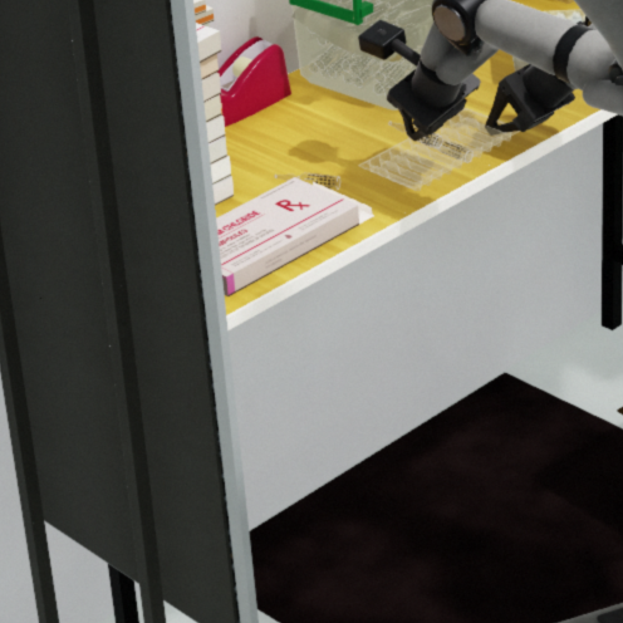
From the lens, the red tape dispenser located at (254, 75) is about 3.09 m away.
The distance separating the red tape dispenser located at (254, 75) and point (358, 221) is roughly 0.34 m.
In camera coordinates, point (358, 221) has a depth of 2.84 m.
The segment joining point (212, 11) and point (205, 93) has a length of 0.16 m.
